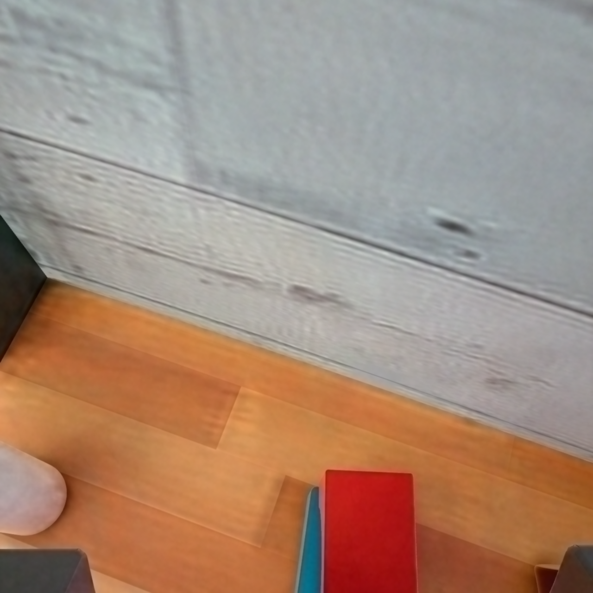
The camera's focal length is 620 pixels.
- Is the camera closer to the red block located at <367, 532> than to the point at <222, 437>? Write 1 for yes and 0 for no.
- 1
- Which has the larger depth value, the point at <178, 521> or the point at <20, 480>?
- the point at <178, 521>
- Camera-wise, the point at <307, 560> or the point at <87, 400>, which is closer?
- the point at <307, 560>
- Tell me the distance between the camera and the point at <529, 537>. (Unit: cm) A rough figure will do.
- 26 cm
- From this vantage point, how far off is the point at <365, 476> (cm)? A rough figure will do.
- 21 cm
